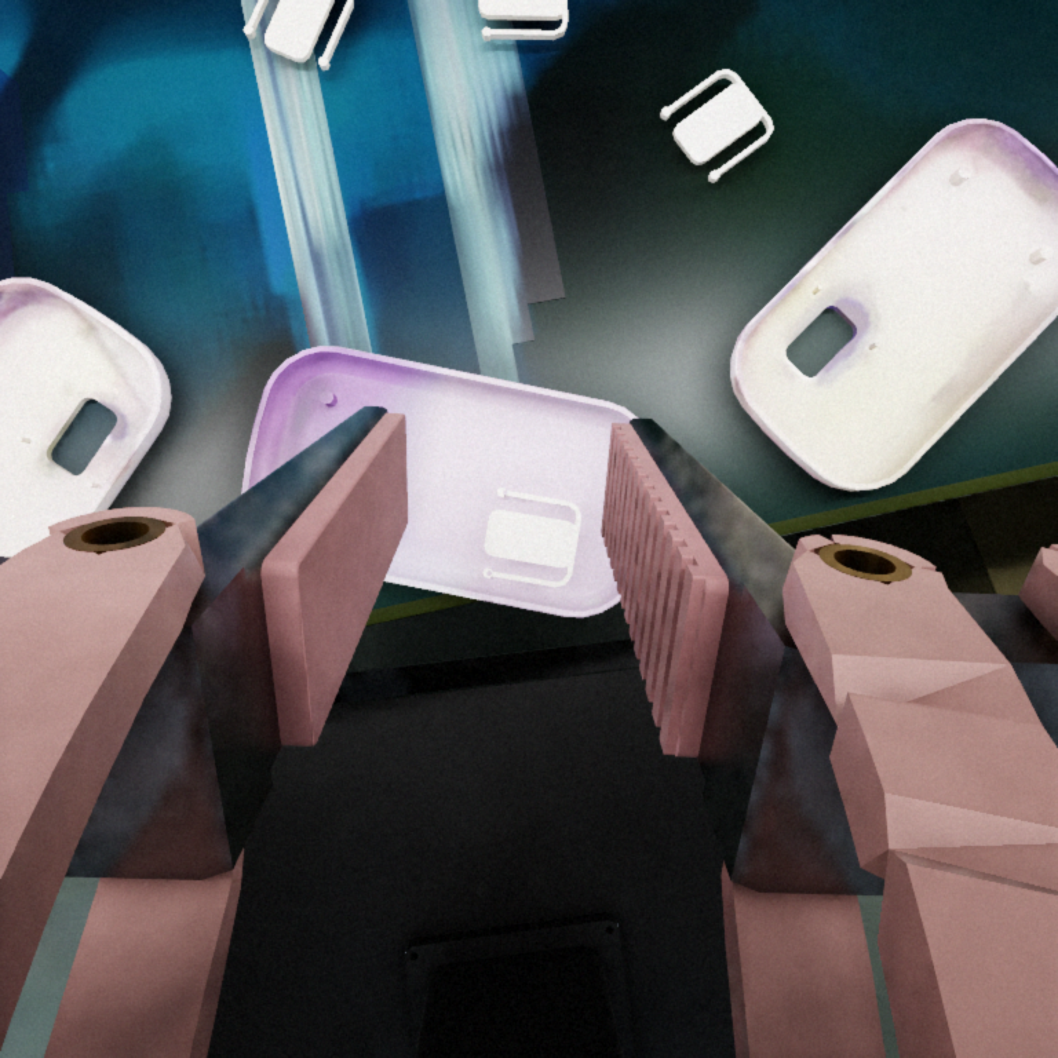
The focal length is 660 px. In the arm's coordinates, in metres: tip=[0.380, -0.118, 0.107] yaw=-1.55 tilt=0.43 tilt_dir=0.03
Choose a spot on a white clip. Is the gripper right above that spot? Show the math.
White clip: at (498, 7)
Spot straight below the gripper: (508, 493)
Error right in the image: about -0.007 m
Error up in the image: about 0.111 m
Image right, in the arm's axes = (cos(yaw), sin(yaw)) = (cos(-1.55), sin(-1.55)) = (0.021, -1.000)
Image up, in the arm's axes = (-sin(yaw), cos(yaw)) = (1.000, 0.021)
Move = error right * image right + error up * image up = -0.007 * (0.021, -1.000) + 0.111 * (1.000, 0.021) = (0.111, 0.009) m
New position = tip + move = (0.380, -0.118) + (0.111, 0.009) = (0.491, -0.109) m
Length of the move = sqrt(0.111^2 + 0.009^2) = 0.111 m
Lined up (within 0.02 m)? 0.111 >= 0.02, so no
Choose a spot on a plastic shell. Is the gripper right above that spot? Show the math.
Plastic shell: at (926, 254)
Spot straight below the gripper: (508, 493)
Error right in the image: about 0.095 m
Error up in the image: about 0.060 m
Image right, in the arm's axes = (cos(yaw), sin(yaw)) = (cos(-1.55), sin(-1.55)) = (0.021, -1.000)
Image up, in the arm's axes = (-sin(yaw), cos(yaw)) = (1.000, 0.021)
Move = error right * image right + error up * image up = 0.095 * (0.021, -1.000) + 0.060 * (1.000, 0.021) = (0.062, -0.094) m
New position = tip + move = (0.380, -0.118) + (0.062, -0.094) = (0.442, -0.212) m
Length of the move = sqrt(0.062^2 + (-0.094)^2) = 0.113 m
Lined up (within 0.02 m)? 0.113 >= 0.02, so no
